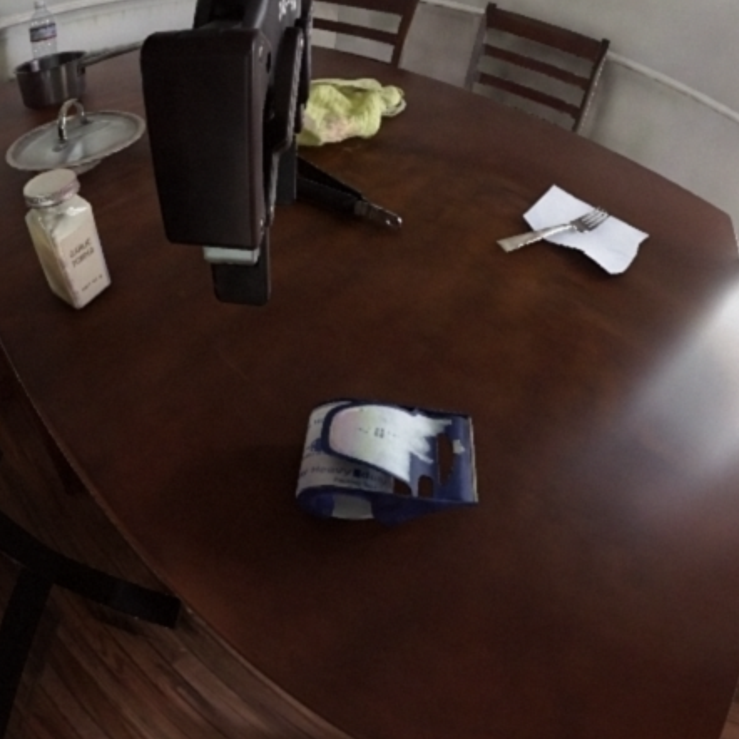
Depth of the steel pot lid at (x=44, y=151) from the viewer (cm)? Digits only.
38.0
closer to camera: the surface at (x=206, y=572) or the spice jar at (x=56, y=244)?
surface at (x=206, y=572)
How far back from the lens is the steel saucepan at (x=45, y=81) (cm)? Digits only.
50.1
